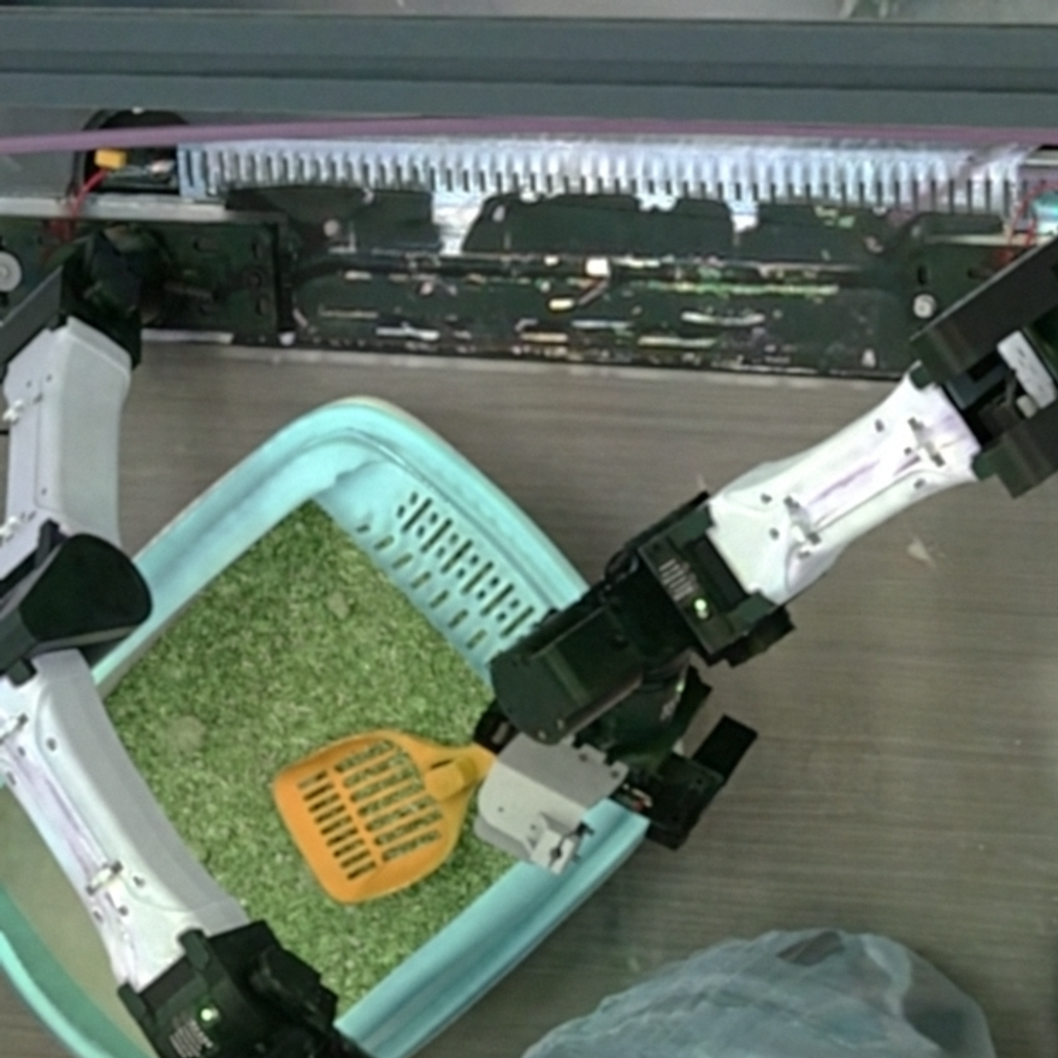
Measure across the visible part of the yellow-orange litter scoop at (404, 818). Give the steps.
Real span ≈ 10.0 cm
Opposite edges: (362, 733), (430, 870)
Span in the image = sqrt((430 - 362)^2 + (870 - 733)^2) = 153 px
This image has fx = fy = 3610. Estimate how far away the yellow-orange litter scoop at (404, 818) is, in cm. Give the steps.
Depth = focal length * real span / span in the image = 3610 * 10.0 / 153 = 235.9 cm
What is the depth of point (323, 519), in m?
2.292
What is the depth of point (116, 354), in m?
2.143
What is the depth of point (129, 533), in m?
2.362
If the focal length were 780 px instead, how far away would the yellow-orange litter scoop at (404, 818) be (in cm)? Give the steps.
Depth = focal length * real span / span in the image = 780 * 10.0 / 153 = 51.0 cm
